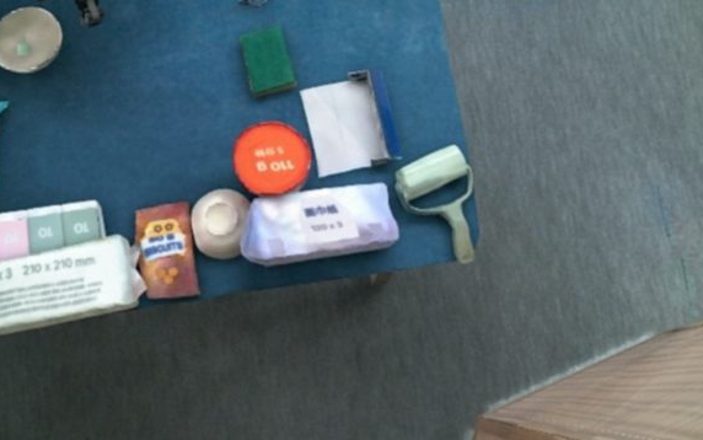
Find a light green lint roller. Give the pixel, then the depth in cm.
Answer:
(427, 170), 142.5 cm

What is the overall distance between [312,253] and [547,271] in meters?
1.031

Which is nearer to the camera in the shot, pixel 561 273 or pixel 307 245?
pixel 307 245

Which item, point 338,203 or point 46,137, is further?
point 46,137

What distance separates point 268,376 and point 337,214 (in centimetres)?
90.5

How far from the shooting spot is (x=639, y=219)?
2254mm

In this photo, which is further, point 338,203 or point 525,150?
point 525,150

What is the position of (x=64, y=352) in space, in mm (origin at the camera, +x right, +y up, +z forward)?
(-702, -323, 2137)

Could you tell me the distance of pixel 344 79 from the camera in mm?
1501

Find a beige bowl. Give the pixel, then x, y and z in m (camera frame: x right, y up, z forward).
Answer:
(9, 37), at (-0.578, 0.308, 1.472)

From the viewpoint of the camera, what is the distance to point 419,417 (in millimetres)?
2135

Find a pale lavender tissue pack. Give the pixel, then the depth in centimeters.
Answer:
(333, 215), 134.6 centimeters

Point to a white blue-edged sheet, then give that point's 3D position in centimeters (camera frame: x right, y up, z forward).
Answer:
(357,140), at (0.9, 13.4, 147.5)

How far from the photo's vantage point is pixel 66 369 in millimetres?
2129

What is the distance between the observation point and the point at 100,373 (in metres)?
2.130

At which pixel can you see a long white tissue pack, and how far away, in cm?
(43, 288), 133.5 cm

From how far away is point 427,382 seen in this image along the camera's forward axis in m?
2.152

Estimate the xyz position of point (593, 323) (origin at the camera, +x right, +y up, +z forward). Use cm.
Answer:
(60.5, -26.0, 219.6)

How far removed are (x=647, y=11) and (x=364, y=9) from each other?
3.819 ft

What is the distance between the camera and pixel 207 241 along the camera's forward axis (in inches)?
54.72

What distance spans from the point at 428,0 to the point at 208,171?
19.22 inches

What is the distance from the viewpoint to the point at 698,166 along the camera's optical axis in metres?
2.288

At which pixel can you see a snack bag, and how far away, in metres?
(167, 269), 1.399 metres
